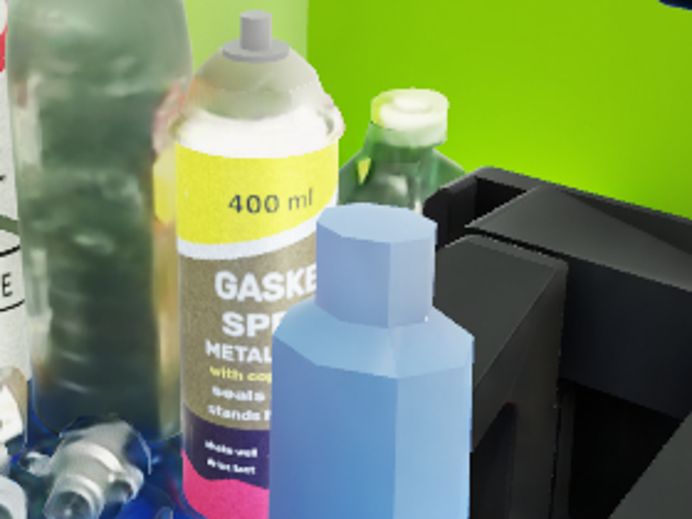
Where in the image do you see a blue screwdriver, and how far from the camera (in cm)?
(399, 490), 14.6 cm

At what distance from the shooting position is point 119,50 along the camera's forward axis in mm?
573

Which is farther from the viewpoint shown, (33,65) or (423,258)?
(33,65)

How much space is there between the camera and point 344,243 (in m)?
0.141

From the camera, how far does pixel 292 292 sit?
0.558 m

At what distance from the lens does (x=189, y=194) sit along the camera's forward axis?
549mm

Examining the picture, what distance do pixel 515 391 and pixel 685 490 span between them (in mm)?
37

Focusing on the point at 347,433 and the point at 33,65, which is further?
the point at 33,65

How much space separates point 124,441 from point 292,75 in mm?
167

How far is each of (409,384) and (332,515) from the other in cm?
1.7

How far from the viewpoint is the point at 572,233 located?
8.98 inches

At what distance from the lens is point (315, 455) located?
0.147 m

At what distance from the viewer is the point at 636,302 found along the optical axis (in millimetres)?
214

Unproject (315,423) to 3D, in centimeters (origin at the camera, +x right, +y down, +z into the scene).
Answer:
(-0.3, 1.6, 14.6)

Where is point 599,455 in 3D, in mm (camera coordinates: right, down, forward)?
(43, 33, 253)

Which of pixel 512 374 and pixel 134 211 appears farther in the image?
pixel 134 211

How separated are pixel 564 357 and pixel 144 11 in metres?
0.385

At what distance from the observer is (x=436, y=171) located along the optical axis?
0.679 meters
